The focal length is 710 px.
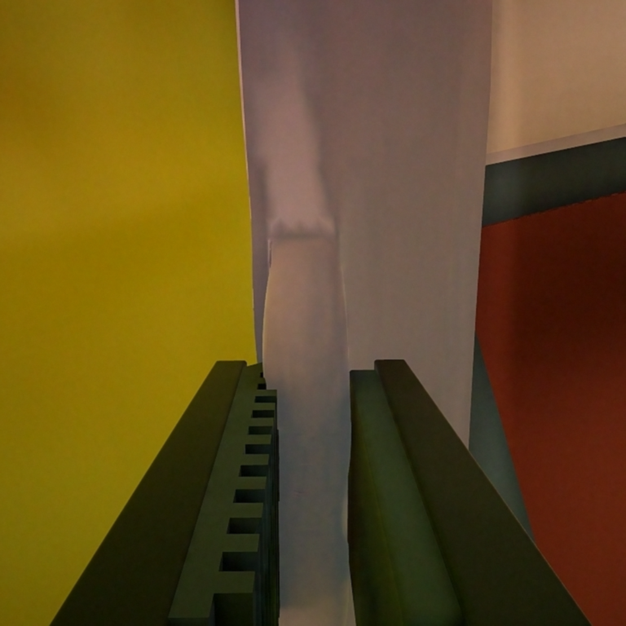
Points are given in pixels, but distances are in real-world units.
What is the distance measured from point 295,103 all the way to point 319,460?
40 mm

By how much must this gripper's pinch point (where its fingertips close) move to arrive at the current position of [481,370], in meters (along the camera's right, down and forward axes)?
(0.053, 0.001, 0.137)

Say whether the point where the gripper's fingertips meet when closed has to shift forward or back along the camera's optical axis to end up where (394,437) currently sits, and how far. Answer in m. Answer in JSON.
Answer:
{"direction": "back", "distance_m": 0.023}

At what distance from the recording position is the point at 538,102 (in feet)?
0.60

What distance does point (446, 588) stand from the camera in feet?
0.12

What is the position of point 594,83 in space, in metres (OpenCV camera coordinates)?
(0.069, -0.056, 0.173)

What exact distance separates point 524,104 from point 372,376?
0.13m

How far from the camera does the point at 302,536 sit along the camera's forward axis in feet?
0.24

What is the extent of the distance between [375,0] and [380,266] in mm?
38

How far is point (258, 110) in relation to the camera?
0.08 metres

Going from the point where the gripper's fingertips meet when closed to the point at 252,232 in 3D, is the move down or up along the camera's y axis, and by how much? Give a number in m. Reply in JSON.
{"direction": "up", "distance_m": 0.026}

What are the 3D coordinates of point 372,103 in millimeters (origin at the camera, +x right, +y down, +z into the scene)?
(8, -30, 101)

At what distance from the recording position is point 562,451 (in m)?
0.20

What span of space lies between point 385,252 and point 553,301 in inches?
3.92

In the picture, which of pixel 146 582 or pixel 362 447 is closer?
pixel 146 582

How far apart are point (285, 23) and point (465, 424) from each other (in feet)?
0.41

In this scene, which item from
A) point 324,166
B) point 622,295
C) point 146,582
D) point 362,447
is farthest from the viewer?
point 622,295

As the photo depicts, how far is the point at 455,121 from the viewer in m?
0.14

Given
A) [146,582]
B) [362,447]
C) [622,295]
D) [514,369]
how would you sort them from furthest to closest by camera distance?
1. [514,369]
2. [622,295]
3. [362,447]
4. [146,582]

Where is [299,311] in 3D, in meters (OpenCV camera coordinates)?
(-0.001, 0.000, 0.070)

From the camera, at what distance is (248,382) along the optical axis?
0.07 metres

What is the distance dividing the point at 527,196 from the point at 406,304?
8.8cm

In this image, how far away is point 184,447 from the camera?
5.5 centimetres

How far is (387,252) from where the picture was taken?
0.11 metres

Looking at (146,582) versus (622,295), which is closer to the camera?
(146,582)

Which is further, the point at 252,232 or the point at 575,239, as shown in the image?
the point at 575,239

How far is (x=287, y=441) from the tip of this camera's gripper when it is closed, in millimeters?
11
